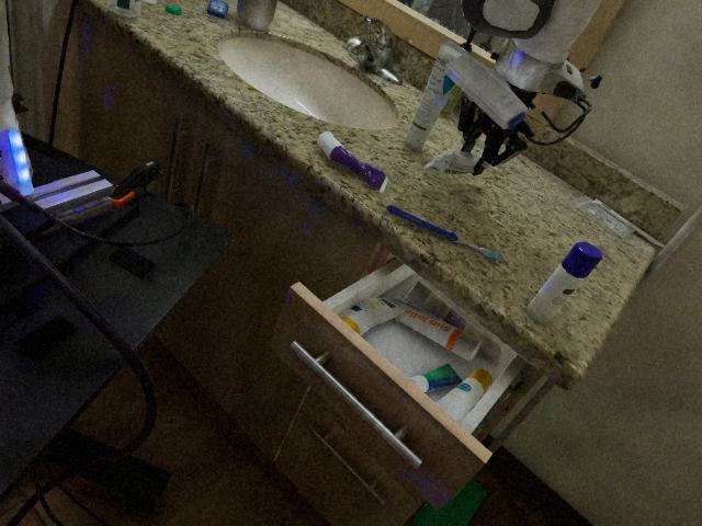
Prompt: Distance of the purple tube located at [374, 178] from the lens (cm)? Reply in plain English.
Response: It's 81.3 centimeters away.

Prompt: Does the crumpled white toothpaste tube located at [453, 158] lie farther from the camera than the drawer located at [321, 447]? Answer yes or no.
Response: no

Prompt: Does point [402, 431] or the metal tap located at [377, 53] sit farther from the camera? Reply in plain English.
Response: I think the metal tap located at [377, 53].

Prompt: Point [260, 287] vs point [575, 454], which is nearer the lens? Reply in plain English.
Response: It looks like point [260, 287] is nearer.

